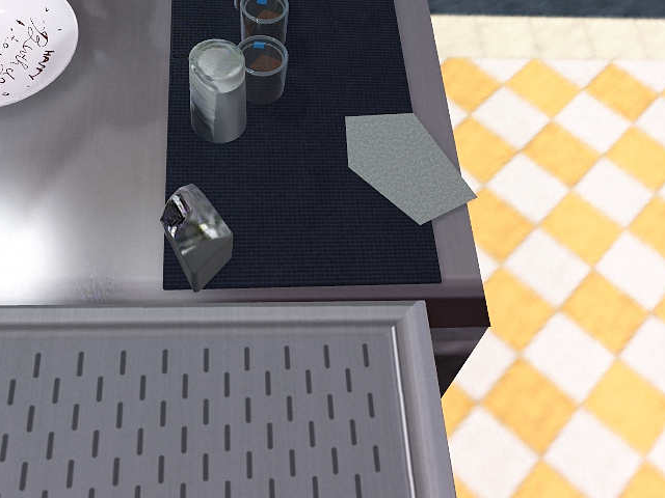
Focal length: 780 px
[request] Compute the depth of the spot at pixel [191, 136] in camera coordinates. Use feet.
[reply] ~4.2ft
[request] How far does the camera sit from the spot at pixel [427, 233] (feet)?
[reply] ~4.0ft
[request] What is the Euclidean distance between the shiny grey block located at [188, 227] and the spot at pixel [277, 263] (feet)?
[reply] ~0.5ft
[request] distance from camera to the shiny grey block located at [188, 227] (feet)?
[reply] ~3.7ft
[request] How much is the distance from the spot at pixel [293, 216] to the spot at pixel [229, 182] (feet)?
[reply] ~0.4ft
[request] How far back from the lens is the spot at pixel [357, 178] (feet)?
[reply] ~4.2ft
